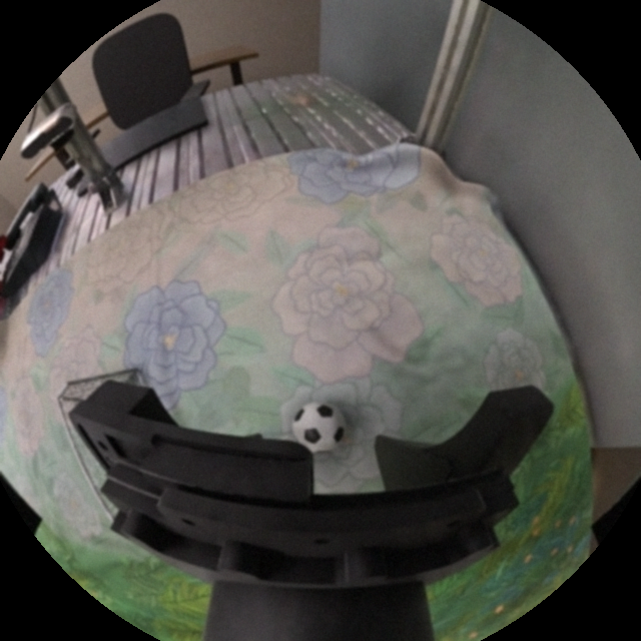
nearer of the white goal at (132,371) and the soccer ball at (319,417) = soccer ball
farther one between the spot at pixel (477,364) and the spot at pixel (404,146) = spot at pixel (404,146)
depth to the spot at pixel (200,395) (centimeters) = 17.6
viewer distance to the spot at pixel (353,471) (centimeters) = 16.0
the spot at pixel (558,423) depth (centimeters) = 16.4
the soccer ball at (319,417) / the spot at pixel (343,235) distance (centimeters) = 16.3
